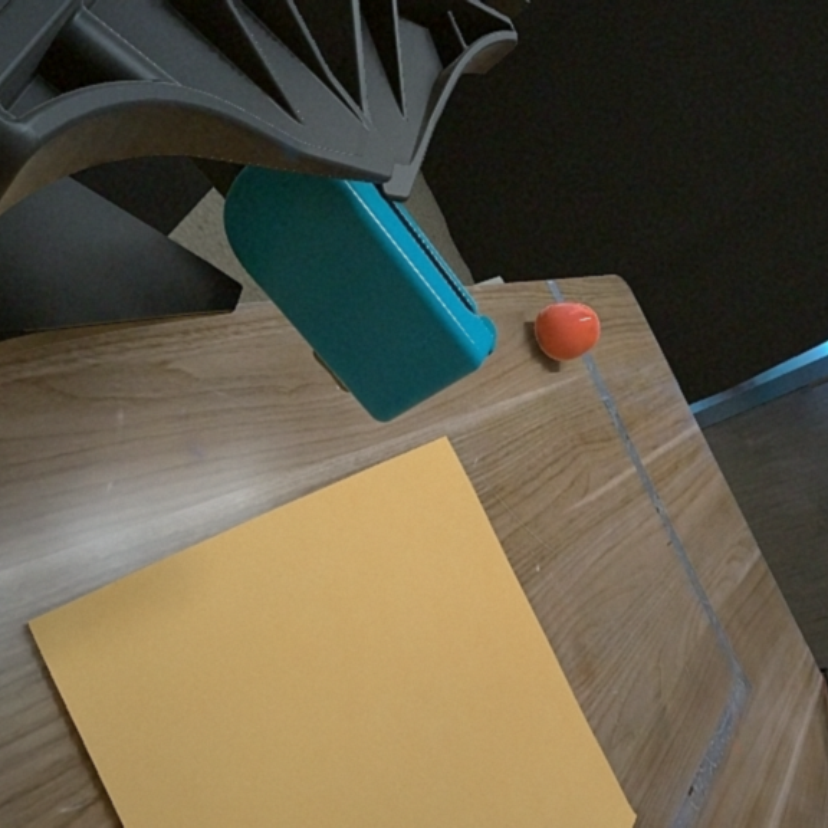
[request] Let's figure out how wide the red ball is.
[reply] Approximately 5.9 cm
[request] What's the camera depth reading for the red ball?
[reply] Approximately 67.1 cm
